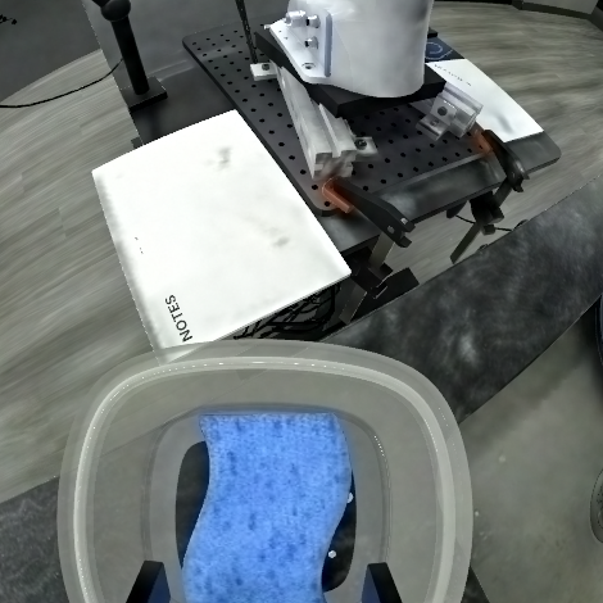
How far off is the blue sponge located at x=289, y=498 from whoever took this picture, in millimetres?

160 millimetres

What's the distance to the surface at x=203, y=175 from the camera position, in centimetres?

41 centimetres

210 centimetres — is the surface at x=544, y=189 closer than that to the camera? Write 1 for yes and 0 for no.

1

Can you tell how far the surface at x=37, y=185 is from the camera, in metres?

1.31 metres

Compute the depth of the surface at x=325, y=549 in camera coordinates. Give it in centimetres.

15 centimetres

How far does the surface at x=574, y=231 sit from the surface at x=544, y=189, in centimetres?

157 centimetres

